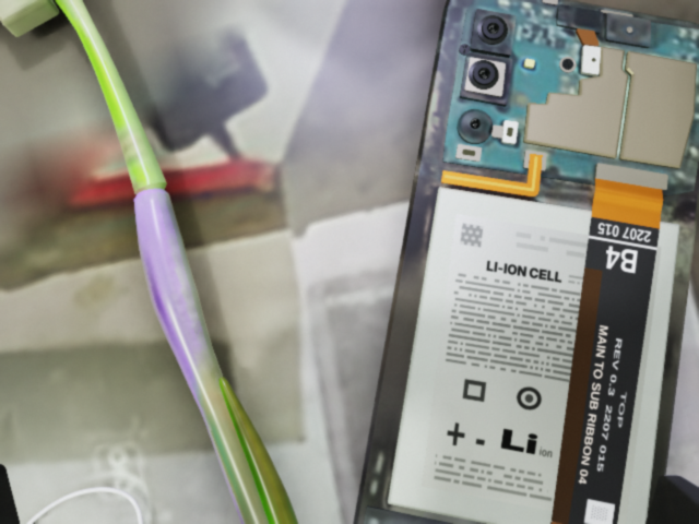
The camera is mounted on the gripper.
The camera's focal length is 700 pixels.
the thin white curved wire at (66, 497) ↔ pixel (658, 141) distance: 17.5 centimetres
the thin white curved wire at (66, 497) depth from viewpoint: 17.3 centimetres
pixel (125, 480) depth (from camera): 17.5 centimetres
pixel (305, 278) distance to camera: 18.2 centimetres
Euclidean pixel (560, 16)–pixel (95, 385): 15.5 centimetres
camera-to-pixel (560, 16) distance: 18.5 centimetres
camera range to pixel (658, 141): 18.1 centimetres
